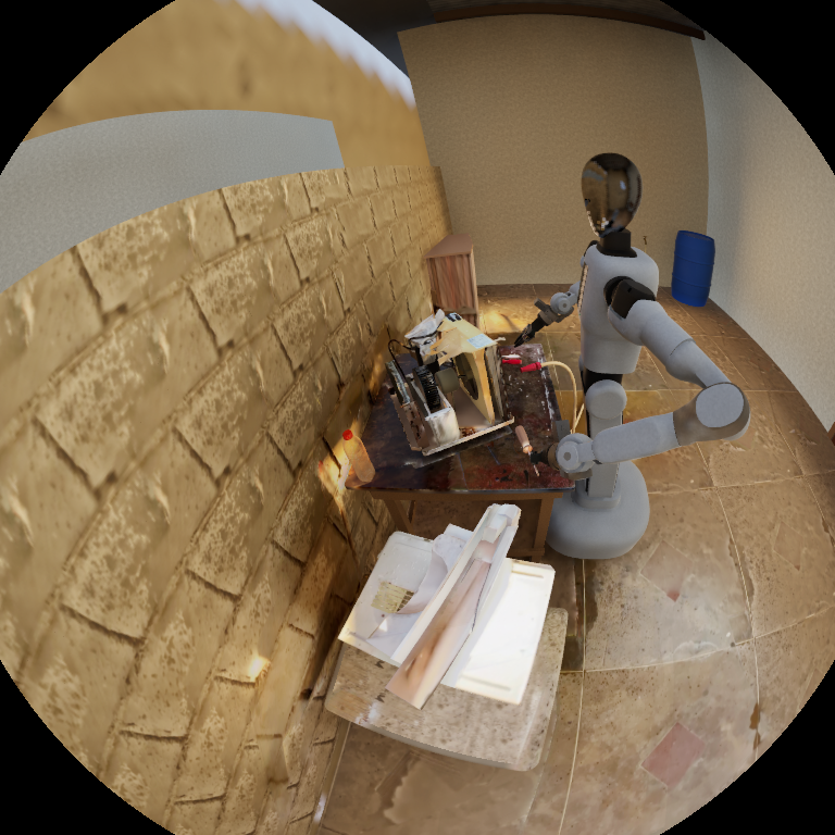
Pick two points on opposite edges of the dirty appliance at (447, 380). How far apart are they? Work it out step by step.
True size ≈ 36.5 cm
Edges: (434, 343), (468, 439)
Size in the image = √((468 − 434)² + (439 − 343)²) = 102 px
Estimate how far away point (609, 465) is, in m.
1.153
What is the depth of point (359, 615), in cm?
72.2
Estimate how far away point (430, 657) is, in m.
0.565
